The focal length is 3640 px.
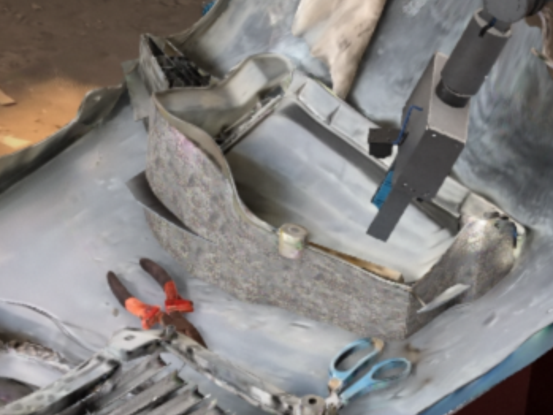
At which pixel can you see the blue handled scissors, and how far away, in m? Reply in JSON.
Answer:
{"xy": [339, 376], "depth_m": 3.818}

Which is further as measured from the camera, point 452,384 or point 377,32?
point 377,32

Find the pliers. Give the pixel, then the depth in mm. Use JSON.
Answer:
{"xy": [151, 312], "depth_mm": 3938}

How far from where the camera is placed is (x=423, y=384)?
379.1 centimetres

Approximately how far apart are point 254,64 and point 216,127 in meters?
0.09

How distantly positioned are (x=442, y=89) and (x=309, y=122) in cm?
36.7

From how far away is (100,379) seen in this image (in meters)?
3.75

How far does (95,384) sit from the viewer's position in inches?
147.41

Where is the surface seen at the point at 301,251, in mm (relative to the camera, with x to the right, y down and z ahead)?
(27, 47, 3895)

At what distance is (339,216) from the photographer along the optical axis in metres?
3.97

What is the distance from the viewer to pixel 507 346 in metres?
3.78

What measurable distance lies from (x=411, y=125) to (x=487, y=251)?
6.94 inches

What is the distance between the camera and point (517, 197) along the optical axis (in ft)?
12.83

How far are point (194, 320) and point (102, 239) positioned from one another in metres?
0.18

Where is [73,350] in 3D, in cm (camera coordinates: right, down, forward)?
(-21.8, 15.4, 391.4)

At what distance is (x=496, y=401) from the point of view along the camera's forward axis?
441.3 cm

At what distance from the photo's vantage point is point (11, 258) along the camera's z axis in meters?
4.03

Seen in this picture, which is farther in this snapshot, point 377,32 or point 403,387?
point 377,32
